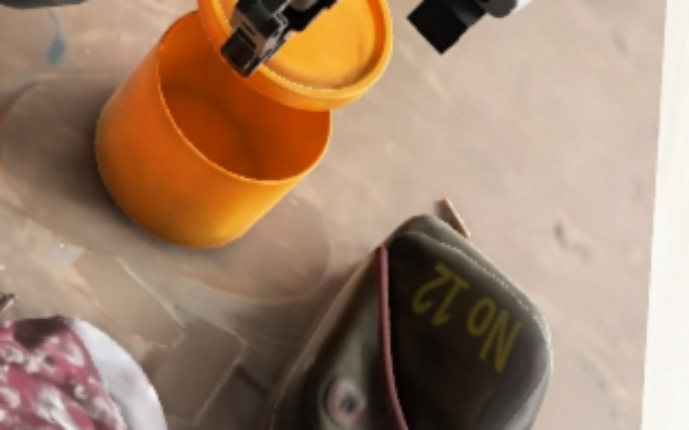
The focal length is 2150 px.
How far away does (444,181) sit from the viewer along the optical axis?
1.381 meters

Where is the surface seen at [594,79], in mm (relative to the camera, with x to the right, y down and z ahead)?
(172, -94, 1499)

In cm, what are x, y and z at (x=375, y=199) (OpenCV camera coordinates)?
(1.9, -1.0, 134.4)

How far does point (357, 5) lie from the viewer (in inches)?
48.86

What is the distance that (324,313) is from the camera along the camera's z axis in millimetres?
1281

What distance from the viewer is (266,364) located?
1241 millimetres

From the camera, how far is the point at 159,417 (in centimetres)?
117.8

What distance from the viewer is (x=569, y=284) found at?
1394 millimetres

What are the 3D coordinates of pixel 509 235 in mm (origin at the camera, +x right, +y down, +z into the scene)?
(105, 13, 1388)

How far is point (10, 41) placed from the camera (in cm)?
125.6

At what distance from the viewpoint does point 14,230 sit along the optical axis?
1.195m

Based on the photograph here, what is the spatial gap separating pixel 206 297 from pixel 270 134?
112mm

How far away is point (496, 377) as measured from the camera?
4.018ft

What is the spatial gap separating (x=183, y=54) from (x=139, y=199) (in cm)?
10.0
